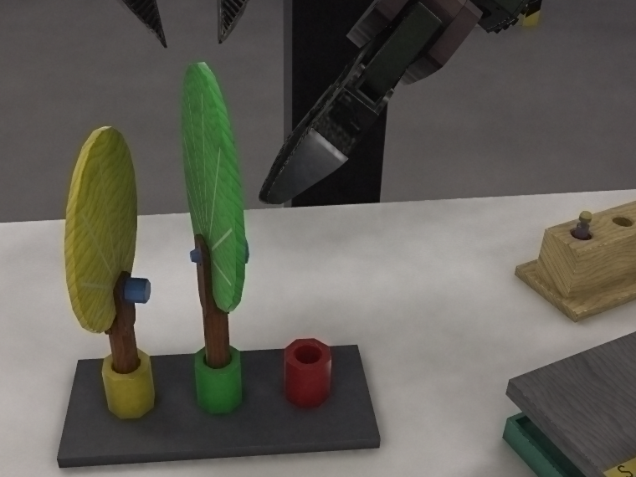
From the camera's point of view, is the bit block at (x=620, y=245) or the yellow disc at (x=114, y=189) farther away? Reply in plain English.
The bit block is more distant.

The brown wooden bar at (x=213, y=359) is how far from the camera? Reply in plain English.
It's roughly 502 mm from the lens.

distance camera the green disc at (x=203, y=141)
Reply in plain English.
It's roughly 421 mm from the lens.

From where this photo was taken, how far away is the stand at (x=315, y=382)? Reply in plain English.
I'd say 514 mm.

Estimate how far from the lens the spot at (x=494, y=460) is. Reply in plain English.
Its depth is about 508 mm.

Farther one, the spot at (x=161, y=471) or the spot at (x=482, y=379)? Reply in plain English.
That's the spot at (x=482, y=379).

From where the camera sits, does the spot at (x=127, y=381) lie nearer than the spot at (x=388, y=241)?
yes

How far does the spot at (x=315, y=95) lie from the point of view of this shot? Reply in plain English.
Approximately 1106 mm.

